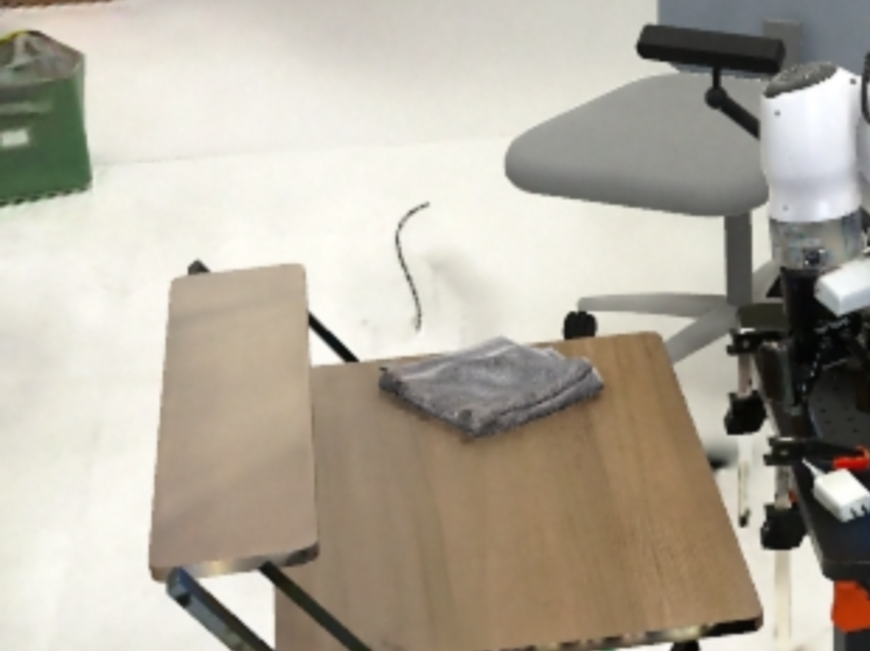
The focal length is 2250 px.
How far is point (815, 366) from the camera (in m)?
2.132
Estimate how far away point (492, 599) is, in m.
2.112
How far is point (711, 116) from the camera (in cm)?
382.7
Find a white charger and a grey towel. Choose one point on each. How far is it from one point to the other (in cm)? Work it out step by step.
White charger: at (837, 484), depth ≈ 221.7 cm
Grey towel: at (481, 402), depth ≈ 240.7 cm
Offset in the image plane ≈ 38.1 cm
Depth offset = 240.7 - 221.7 = 19.0 cm
Straight-line distance = √(offset in the image plane² + depth offset²) = √(38.1² + 19.0²) = 42.6 cm
